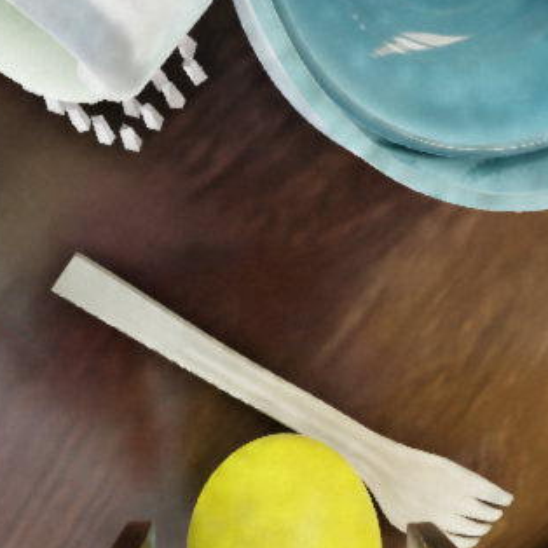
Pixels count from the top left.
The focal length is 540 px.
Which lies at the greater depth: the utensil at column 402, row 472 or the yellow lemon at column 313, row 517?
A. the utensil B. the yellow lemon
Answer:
A.
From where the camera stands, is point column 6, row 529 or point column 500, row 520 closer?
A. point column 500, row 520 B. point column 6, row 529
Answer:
B.
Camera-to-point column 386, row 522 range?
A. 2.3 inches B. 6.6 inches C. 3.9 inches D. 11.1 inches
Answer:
B.
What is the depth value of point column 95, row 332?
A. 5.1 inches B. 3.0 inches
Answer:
A.
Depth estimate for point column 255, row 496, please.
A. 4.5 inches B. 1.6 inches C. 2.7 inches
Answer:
A.
